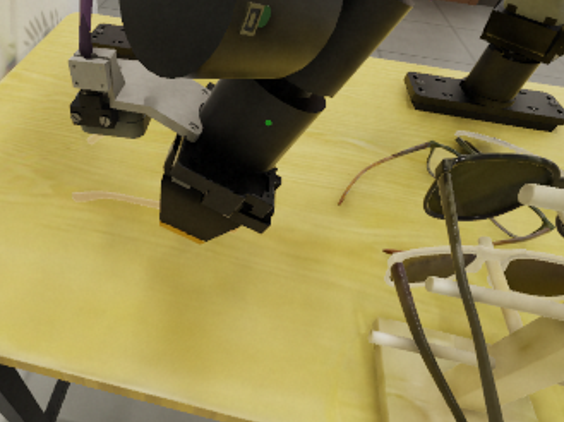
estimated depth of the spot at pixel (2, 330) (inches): 9.3
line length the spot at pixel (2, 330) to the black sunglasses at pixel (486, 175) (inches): 13.0
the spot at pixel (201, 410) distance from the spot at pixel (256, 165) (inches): 6.6
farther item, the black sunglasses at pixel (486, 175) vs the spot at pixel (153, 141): spot at pixel (153, 141)
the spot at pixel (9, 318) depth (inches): 9.6
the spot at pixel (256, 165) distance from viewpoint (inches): 8.9
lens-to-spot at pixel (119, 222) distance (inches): 13.1
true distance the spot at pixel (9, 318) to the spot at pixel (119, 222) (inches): 4.9
